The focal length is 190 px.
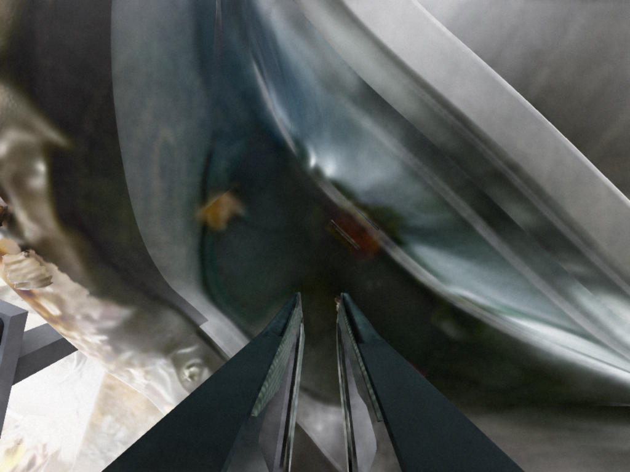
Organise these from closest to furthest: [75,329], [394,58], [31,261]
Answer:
[394,58]
[31,261]
[75,329]

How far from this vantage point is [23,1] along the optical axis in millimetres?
54

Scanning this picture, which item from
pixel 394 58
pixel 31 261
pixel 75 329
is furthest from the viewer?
pixel 75 329

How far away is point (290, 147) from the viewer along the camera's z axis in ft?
0.370

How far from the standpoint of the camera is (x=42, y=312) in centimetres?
8.6

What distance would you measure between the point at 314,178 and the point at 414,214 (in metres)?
0.064

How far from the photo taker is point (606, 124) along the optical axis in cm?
8.9

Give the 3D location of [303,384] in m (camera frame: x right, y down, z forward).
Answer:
(-0.007, 0.095, 0.119)

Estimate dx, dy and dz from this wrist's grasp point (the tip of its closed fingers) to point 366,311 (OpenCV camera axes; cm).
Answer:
(3.2, 1.5, 2.6)

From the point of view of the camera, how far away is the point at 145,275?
0.096 meters

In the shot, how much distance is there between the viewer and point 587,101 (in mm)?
89

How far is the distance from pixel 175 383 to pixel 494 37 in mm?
250

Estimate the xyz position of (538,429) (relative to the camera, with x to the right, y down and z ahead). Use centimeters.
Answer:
(10.4, 9.1, 8.7)

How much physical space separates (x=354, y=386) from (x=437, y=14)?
0.178 metres

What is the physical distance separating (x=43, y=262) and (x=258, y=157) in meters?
0.102

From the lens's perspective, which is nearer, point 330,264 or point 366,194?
point 366,194

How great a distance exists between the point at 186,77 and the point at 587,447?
237mm

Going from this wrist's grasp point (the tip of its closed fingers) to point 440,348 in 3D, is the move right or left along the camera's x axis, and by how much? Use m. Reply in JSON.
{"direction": "right", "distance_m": 0.074}

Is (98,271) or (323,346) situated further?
(323,346)

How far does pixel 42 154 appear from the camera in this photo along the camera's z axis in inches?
2.58

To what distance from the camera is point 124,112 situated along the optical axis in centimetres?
7.6

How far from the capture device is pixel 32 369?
252 millimetres

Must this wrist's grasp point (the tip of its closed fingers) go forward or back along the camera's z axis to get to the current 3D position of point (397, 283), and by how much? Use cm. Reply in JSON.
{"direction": "forward", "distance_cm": 2.6}

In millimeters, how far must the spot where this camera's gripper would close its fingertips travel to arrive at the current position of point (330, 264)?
32

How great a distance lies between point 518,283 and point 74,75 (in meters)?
0.167

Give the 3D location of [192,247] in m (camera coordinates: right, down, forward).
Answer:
(-0.074, 0.007, 0.112)

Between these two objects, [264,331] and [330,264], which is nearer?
[264,331]
